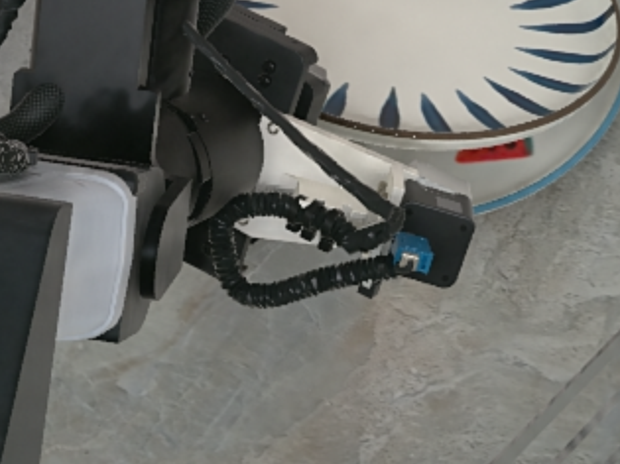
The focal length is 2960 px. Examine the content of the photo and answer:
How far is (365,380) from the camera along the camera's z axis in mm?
1268

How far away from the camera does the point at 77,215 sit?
3.064 ft

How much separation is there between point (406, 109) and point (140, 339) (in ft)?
0.50

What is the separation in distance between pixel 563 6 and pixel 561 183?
0.283ft

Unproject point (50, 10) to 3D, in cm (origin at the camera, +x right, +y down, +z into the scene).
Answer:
(-9.2, -7.8, 104.5)

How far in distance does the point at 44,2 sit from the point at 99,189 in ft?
0.36

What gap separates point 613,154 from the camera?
1.33 m

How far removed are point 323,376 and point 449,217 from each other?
0.15 metres

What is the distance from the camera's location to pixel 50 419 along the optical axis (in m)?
1.26

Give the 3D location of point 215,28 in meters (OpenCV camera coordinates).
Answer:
(-0.037, -0.080, 1.160)

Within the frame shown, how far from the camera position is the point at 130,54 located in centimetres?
104.5

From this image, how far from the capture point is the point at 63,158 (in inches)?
39.83

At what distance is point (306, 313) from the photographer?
4.224 feet

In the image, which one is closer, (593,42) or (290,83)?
(290,83)

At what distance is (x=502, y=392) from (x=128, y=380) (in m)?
0.16

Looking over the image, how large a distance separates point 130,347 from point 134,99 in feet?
0.82

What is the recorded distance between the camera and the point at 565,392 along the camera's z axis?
113.3cm

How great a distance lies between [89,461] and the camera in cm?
124.6

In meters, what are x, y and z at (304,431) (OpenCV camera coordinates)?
(-0.003, 0.084, 1.254)
